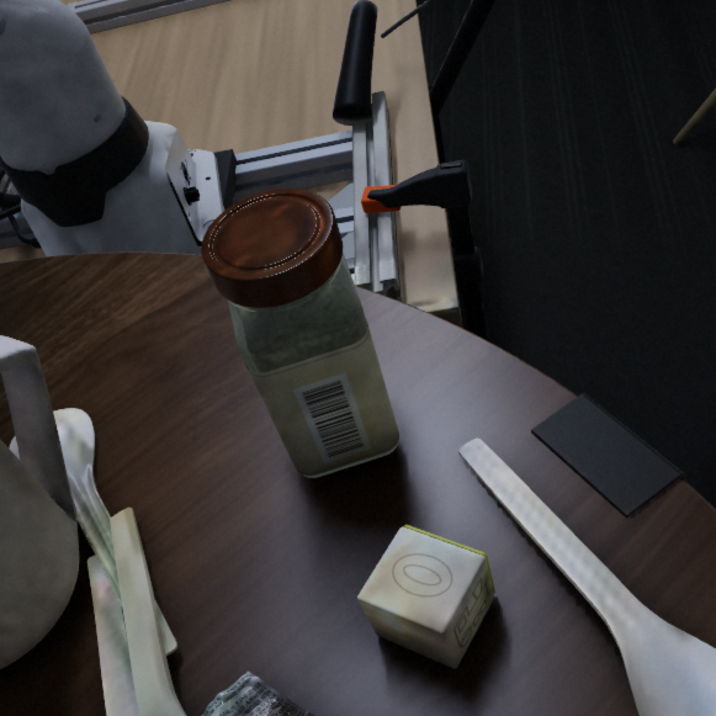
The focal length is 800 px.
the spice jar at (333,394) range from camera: 282 mm
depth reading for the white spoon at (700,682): 236 mm
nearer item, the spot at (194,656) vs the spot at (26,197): the spot at (194,656)
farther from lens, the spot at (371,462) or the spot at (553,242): the spot at (553,242)
